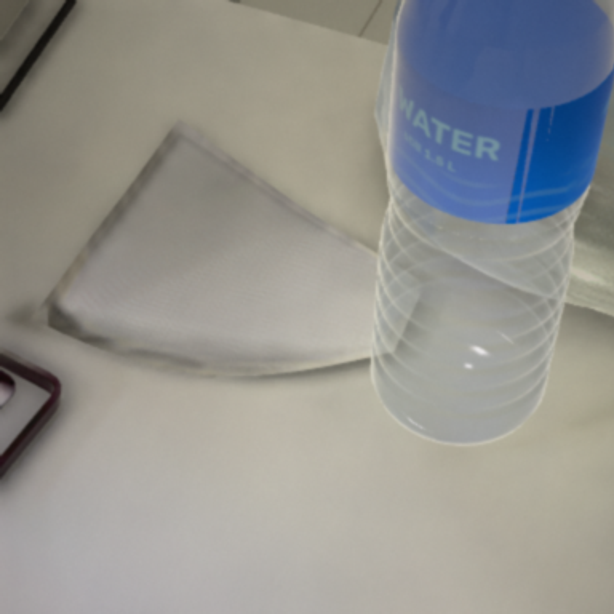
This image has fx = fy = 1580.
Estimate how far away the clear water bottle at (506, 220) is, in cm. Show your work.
Actual size ~ 8.3 cm
Edges: (385, 211), (573, 225)
Size in the image = sqrt((573 - 385)**2 + (225 - 211)**2) = 189 px
Depth = focal length * actual size / size in the image = 1580 * 8.3 / 189 = 69.4 cm
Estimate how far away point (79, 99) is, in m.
0.907
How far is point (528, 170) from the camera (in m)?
0.617
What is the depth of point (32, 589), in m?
0.693
